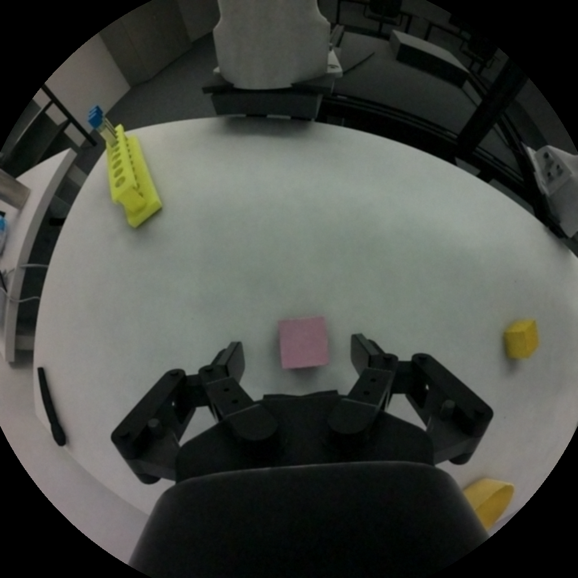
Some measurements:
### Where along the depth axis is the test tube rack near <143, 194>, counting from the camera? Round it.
0.21 m.

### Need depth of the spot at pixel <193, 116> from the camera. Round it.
1.27 m.

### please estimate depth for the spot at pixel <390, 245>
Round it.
0.20 m.

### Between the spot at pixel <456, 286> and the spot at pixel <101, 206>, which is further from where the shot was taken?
The spot at pixel <101, 206>.

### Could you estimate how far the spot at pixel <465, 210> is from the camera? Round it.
0.21 m.

